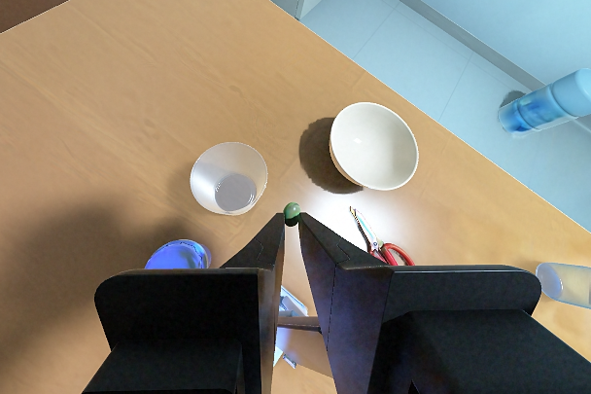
The TCP must translate sideways to align with the china rice bowl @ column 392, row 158, by 19 cm right.
The side of the gripper that the red scissors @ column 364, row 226 is on is the right.
Measured sideways from the fingers, the position of the drinking glass is 9 cm left.
